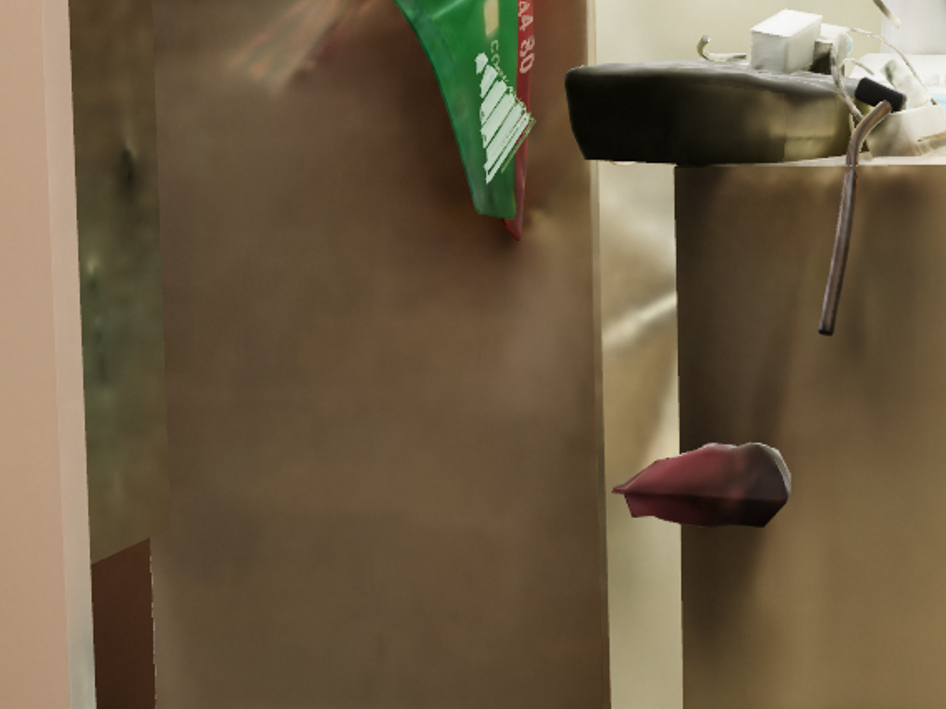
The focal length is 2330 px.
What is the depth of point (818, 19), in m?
1.626
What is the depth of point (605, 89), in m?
1.548
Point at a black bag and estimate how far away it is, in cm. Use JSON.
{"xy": [733, 127], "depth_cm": 147.1}
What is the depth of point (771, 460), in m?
1.401
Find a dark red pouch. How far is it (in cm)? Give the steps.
Pixel: (755, 485)
Edges: (619, 485), (791, 485)
Size in the image = 791 − 619 = 172 px
Real size ≈ 10.8 cm
Depth = focal length × real size / size in the image = 2330 × 10.8 / 172 = 146.3 cm
